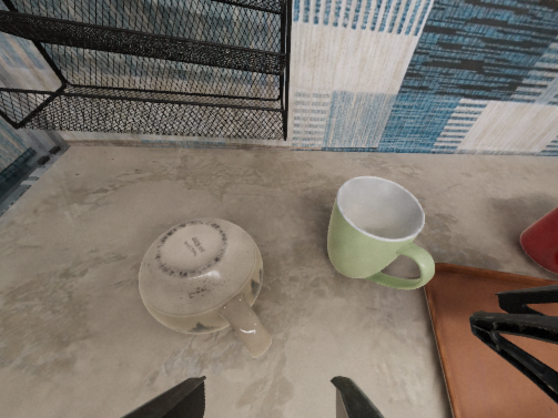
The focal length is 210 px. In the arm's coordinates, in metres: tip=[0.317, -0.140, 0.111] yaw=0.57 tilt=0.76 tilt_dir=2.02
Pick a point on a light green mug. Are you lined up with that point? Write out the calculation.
Light green mug: pixel (361, 242)
Going straight down, the gripper lands at: (275, 394)
Gap right in the image ≈ 0.066 m
Gap up in the image ≈ 0.104 m
Image right, in the arm's axes = (cos(yaw), sin(yaw)) = (cos(0.57), sin(0.57)) = (0.842, 0.540)
Image up, in the arm's axes = (-sin(yaw), cos(yaw)) = (-0.540, 0.842)
Move = gap right × image right + gap up × image up = 0.066 × (0.842, 0.540) + 0.104 × (-0.540, 0.842) = (-0.001, 0.123) m
Goal = tip + move = (0.317, -0.140) + (-0.001, 0.123) = (0.316, -0.017) m
Length of the move = √((-0.001)² + 0.123²) = 0.123 m
Lined up (within 0.02 m)? 0.123 ≥ 0.02, so no
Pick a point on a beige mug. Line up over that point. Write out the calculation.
Beige mug: pixel (183, 283)
Going straight down, the gripper lands at: (275, 394)
Gap right in the image ≈ -0.070 m
Gap up in the image ≈ 0.061 m
Image right, in the arm's axes = (cos(yaw), sin(yaw)) = (cos(0.57), sin(0.57)) = (0.842, 0.540)
Image up, in the arm's axes = (-sin(yaw), cos(yaw)) = (-0.540, 0.842)
Move = gap right × image right + gap up × image up = -0.070 × (0.842, 0.540) + 0.061 × (-0.540, 0.842) = (-0.092, 0.014) m
Goal = tip + move = (0.317, -0.140) + (-0.092, 0.014) = (0.225, -0.126) m
Length of the move = √((-0.092)² + 0.014²) = 0.093 m
Lined up to begin with (within 0.02 m)? 0.093 ≥ 0.02, so no
